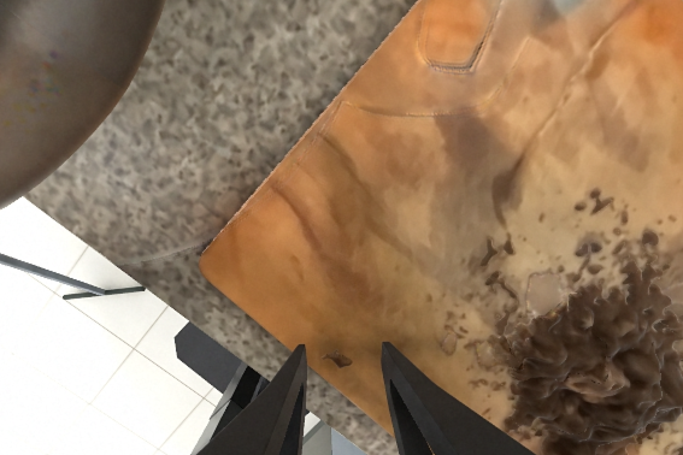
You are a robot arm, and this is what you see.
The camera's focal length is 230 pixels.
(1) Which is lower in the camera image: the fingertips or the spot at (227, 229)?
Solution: the fingertips
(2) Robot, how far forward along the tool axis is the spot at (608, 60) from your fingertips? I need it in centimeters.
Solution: about 3.8 cm
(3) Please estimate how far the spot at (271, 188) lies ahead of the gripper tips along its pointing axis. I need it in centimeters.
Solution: about 2.5 cm
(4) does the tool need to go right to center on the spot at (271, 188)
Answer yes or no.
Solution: no
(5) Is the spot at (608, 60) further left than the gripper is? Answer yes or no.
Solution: no
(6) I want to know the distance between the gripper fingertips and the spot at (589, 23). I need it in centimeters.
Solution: about 16.4 cm
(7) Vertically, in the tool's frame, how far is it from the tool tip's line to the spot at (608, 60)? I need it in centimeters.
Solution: up: 11.6 cm
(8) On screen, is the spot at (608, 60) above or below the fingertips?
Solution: above
